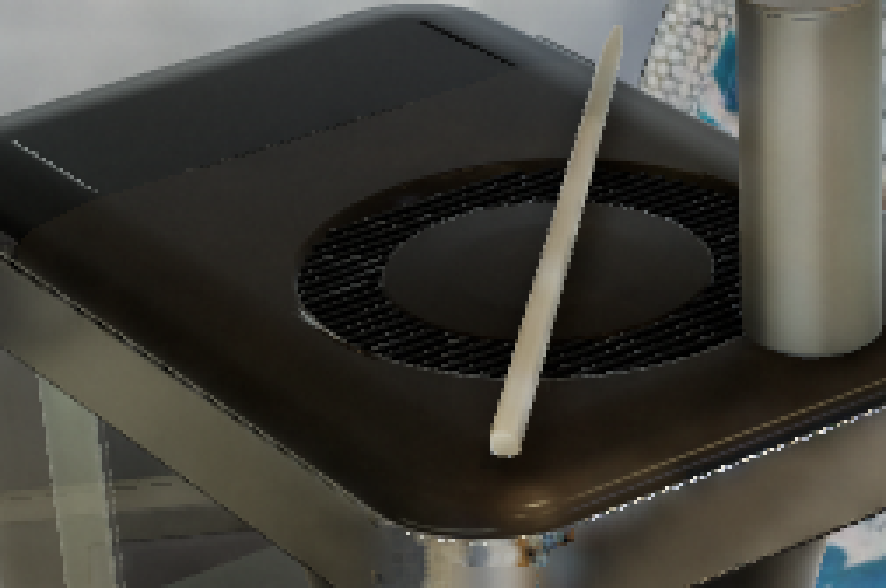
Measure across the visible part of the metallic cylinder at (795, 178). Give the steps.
True span ≈ 3.1 cm
Edges: (738, 178), (881, 178)
Span in pixels = 881 - 738 = 143 px
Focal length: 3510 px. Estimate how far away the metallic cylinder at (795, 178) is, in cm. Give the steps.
Distance from the camera = focal length · true span / span in pixels = 3510 · 3.1 / 143 = 76.1 cm
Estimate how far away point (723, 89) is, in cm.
112.8
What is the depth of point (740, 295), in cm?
80.1
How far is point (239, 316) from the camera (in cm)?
80.0
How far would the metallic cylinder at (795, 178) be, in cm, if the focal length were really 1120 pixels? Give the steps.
Distance from the camera = focal length · true span / span in pixels = 1120 · 3.1 / 143 = 24.3 cm
